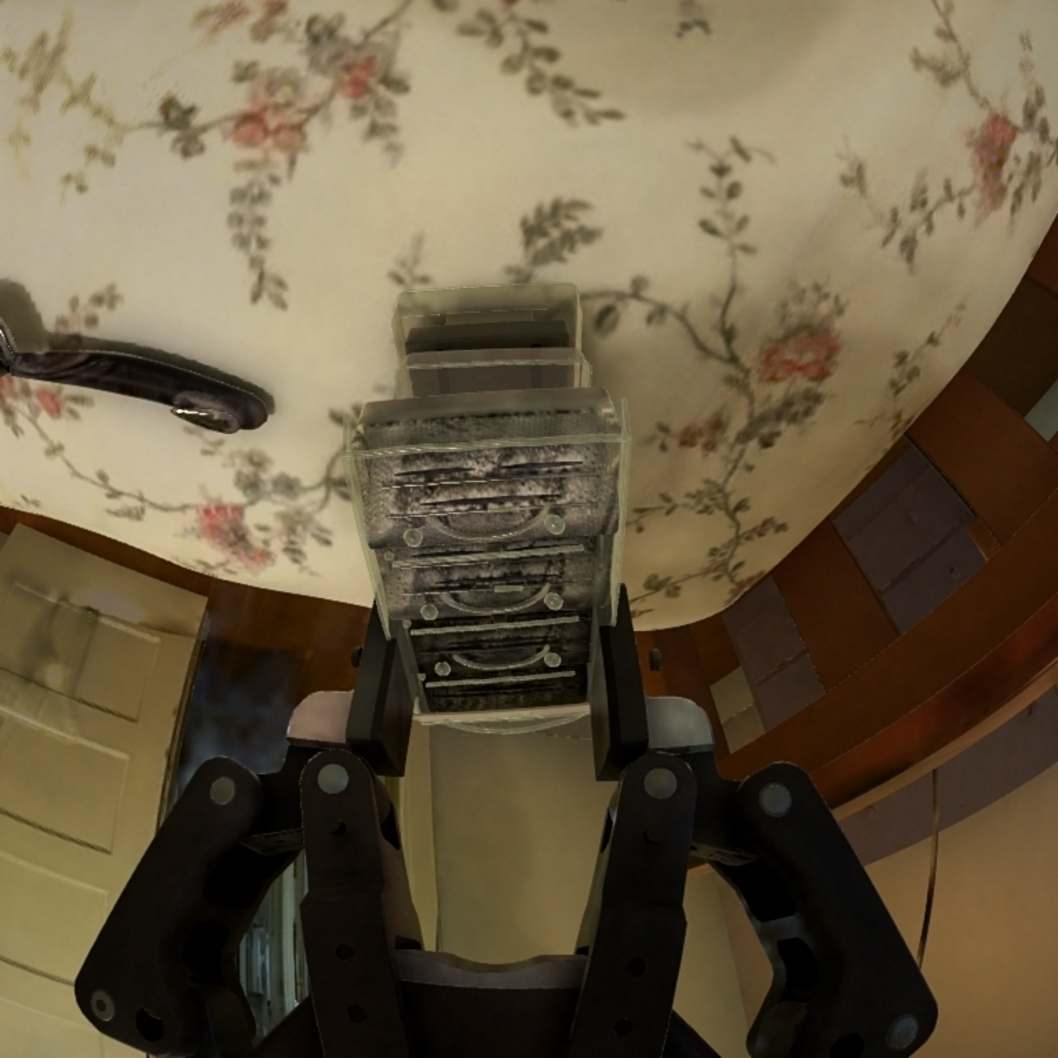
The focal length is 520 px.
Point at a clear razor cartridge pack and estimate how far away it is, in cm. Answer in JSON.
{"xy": [506, 646], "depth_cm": 10.3}
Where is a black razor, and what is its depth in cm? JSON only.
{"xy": [127, 369], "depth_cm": 11.8}
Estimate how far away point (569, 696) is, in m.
0.115
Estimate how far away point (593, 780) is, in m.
1.838
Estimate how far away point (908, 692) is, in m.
0.185
